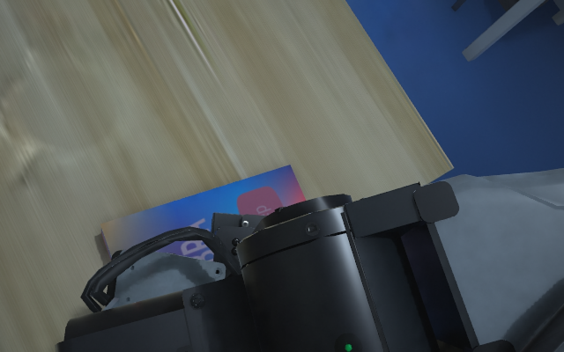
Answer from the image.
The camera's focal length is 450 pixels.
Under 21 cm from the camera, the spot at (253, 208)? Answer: no
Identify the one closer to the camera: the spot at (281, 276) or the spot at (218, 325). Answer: spot at (281, 276)
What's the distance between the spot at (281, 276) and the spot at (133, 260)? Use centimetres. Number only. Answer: 12
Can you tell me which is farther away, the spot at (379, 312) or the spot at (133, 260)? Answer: spot at (133, 260)
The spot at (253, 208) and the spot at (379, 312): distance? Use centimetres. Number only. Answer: 35
